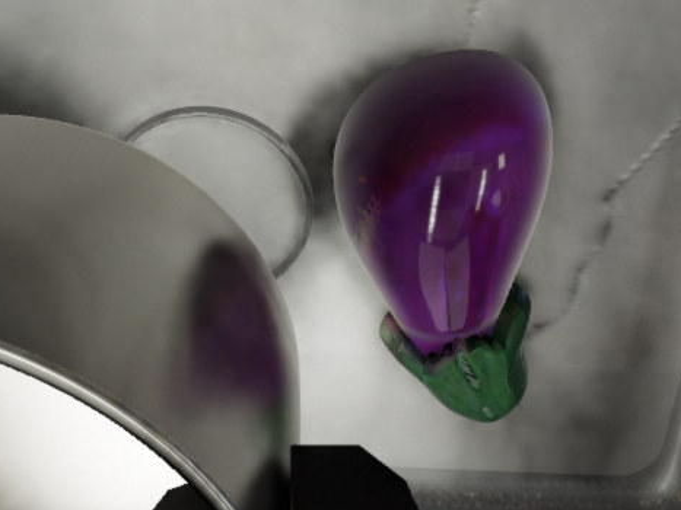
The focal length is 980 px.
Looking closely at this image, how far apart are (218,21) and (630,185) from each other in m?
0.08

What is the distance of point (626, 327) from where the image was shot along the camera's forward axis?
7.92 inches

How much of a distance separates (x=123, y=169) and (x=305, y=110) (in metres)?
0.05

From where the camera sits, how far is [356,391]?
209mm

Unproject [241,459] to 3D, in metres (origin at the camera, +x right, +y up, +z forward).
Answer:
(-0.011, -0.023, 0.110)

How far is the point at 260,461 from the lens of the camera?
4.57 inches

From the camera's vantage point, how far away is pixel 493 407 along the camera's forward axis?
197 millimetres

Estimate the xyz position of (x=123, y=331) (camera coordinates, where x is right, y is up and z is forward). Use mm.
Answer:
(-23, -8, 106)

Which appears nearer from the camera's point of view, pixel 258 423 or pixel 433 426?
pixel 258 423

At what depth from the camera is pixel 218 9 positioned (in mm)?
169

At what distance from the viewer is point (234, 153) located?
0.18 metres

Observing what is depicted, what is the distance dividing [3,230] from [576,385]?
0.441ft

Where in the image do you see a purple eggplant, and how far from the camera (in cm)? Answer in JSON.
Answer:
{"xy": [435, 246], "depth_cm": 16.6}

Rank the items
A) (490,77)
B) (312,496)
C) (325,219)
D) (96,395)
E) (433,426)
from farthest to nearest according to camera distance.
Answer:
(433,426) > (325,219) > (490,77) > (312,496) > (96,395)

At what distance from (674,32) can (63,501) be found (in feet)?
0.45

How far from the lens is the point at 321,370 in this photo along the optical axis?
20.6 centimetres

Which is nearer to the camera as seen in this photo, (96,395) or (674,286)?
(96,395)

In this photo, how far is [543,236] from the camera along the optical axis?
0.627 ft
